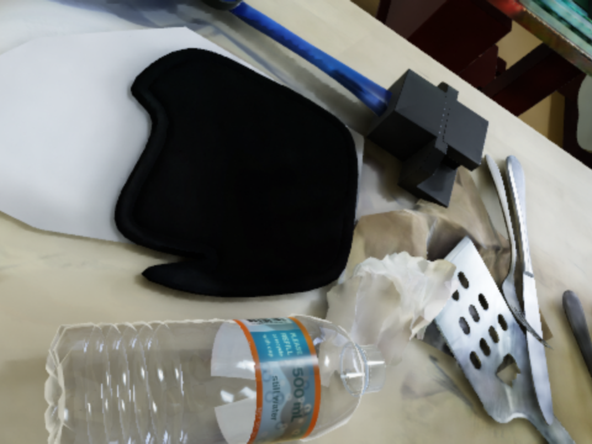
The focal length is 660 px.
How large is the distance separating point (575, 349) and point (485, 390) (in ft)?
0.418

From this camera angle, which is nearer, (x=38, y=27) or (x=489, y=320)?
(x=38, y=27)

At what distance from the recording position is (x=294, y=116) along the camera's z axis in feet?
1.637

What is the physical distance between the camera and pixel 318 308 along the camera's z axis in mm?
451

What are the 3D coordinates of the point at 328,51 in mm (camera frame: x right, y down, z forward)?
(28, -146, 561)

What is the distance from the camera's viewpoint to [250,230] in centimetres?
43.8

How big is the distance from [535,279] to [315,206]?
22.9cm

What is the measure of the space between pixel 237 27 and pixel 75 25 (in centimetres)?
12.9

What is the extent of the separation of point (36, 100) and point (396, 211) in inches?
10.65

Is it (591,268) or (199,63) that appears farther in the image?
(591,268)

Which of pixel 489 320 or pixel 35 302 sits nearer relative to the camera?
pixel 35 302

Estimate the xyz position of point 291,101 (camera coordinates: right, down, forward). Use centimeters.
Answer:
(-0.3, -9.2, 50.3)

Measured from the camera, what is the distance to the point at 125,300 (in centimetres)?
38.4

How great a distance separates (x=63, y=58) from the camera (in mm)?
425

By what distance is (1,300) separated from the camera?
350mm

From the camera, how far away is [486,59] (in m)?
1.953

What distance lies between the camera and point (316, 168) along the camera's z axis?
0.488 metres
